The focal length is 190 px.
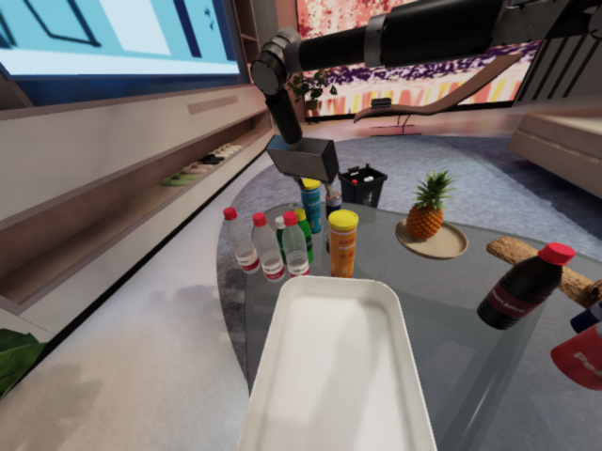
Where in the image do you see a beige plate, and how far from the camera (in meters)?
(445, 247), 0.593 meters

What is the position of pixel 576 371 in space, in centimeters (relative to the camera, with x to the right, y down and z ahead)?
(45.9, 24.4, 31.9)

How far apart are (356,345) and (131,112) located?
162.8 cm

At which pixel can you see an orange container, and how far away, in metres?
(338, 258), 0.490 metres

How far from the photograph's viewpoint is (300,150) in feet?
1.28

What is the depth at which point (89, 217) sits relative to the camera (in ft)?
4.00

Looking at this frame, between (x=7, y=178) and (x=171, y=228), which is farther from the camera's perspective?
(x=171, y=228)

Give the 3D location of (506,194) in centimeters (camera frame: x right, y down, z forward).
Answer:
(153.9, -22.9, 143.2)

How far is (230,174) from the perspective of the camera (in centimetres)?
214.2

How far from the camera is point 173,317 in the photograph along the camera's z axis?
0.94 metres

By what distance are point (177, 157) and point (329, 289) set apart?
2.02 meters

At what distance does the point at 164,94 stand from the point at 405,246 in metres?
1.77

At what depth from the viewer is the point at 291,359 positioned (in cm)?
40.1

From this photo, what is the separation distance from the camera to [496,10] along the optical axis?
6.45 inches

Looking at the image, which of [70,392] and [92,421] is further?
[70,392]

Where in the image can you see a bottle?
(291,236)

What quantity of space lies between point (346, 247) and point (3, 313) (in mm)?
1302

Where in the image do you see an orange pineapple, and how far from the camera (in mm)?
(431, 217), 559 mm

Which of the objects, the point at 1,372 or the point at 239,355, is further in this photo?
the point at 239,355

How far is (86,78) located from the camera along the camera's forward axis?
3.036 feet

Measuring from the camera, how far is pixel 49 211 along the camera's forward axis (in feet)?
3.45
